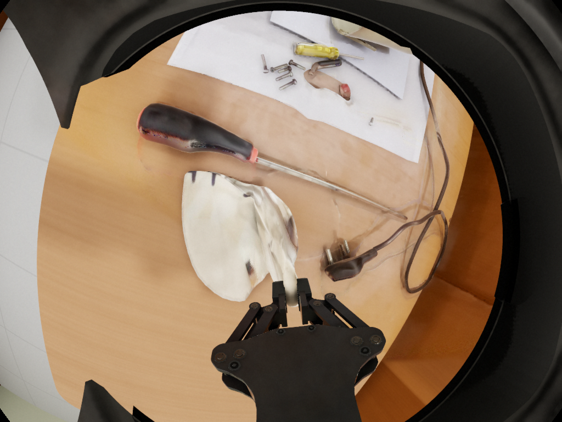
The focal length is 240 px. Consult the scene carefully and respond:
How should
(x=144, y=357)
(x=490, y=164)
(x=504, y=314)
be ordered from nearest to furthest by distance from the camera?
(x=504, y=314) < (x=144, y=357) < (x=490, y=164)

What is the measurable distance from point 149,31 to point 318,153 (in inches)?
10.10

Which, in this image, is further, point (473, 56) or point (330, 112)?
point (330, 112)

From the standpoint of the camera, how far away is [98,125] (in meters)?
0.179

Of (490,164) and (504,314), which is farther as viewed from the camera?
(490,164)

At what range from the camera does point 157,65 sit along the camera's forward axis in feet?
0.610

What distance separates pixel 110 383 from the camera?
22.7cm

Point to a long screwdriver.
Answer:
(163, 122)

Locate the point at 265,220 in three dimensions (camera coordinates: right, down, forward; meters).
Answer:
(-0.014, 0.009, 0.213)

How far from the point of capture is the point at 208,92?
0.209 metres

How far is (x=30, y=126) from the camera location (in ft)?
1.954

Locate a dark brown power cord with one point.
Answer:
[340, 274]

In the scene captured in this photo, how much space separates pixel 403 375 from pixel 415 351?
60 mm

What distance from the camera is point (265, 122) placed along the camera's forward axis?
0.233m

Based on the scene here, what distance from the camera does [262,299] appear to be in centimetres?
27.2

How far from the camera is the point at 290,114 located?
0.784ft

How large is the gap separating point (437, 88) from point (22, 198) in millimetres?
1545

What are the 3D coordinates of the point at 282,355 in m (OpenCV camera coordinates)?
(0.001, 0.071, 0.101)

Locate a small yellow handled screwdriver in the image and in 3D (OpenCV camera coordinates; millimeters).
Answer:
[315, 50], at (38, -174, 214)

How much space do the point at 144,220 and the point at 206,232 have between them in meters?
0.067
